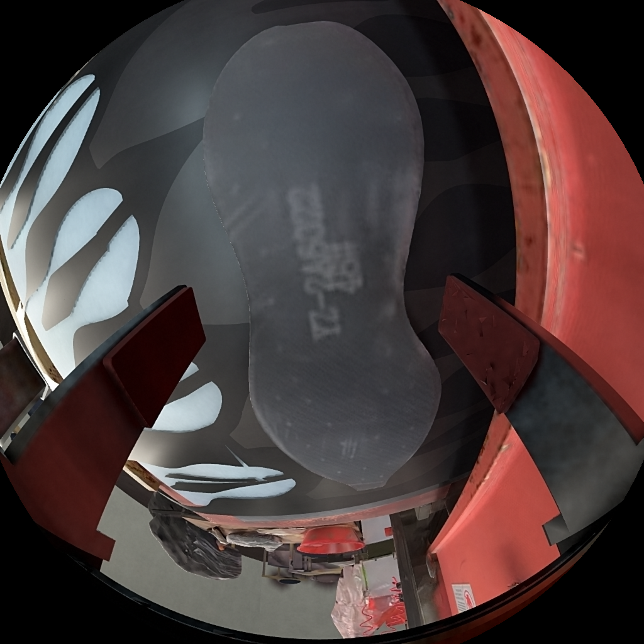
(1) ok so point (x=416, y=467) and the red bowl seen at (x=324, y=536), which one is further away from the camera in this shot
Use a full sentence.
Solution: Of point (x=416, y=467) and the red bowl seen at (x=324, y=536), the camera is farther from the red bowl seen at (x=324, y=536).
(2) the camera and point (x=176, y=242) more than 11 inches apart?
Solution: No
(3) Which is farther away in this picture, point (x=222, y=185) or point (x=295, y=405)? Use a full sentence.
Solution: Comparing point (x=295, y=405) and point (x=222, y=185), the more distant object is point (x=295, y=405).
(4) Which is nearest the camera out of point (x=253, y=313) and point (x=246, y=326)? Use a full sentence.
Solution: Of point (x=253, y=313) and point (x=246, y=326), the lower depth value goes to point (x=253, y=313).
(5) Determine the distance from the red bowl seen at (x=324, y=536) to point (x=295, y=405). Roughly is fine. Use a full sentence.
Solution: From the red bowl seen at (x=324, y=536) to point (x=295, y=405) it is 54 inches.
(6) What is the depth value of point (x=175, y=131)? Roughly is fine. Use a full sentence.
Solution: Point (x=175, y=131) sits 3 inches from the camera.
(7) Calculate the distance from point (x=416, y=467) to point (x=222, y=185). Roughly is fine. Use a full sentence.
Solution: Point (x=222, y=185) lies at a distance from point (x=416, y=467) of about 12 inches.
